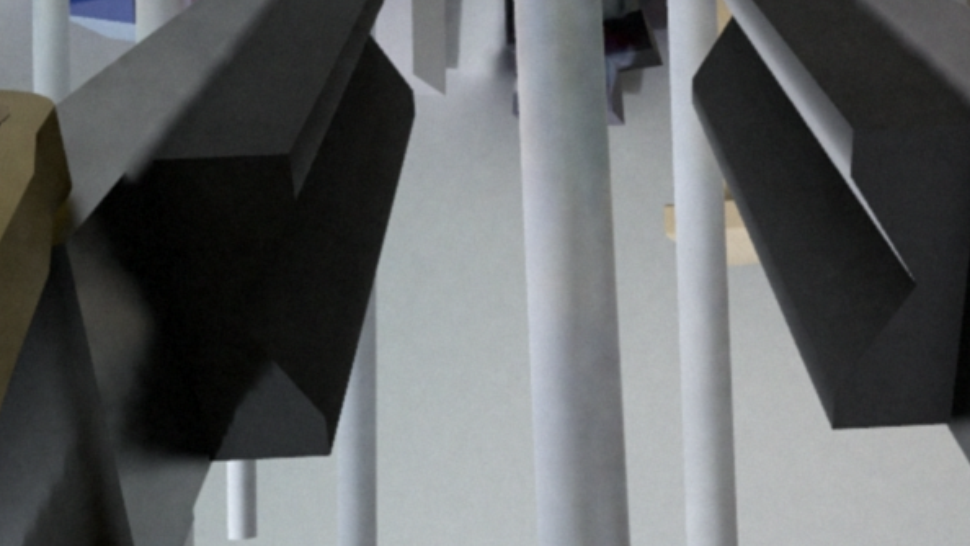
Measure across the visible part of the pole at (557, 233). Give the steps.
Physical span ≈ 1.2 cm
Endpoints: (524, 235), (613, 231)
Span in the image = √((613 - 524)² + (235 - 231)²) = 89 px
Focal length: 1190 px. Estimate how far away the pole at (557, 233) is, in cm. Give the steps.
Distance from the camera = focal length × physical span / span in the image = 1190 × 1.2 / 89 = 16.0 cm
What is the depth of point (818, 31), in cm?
8.6
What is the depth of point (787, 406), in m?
1.43
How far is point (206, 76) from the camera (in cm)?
7.8
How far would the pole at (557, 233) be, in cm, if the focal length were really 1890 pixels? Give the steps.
Distance from the camera = focal length × physical span / span in the image = 1890 × 1.2 / 89 = 25.5 cm
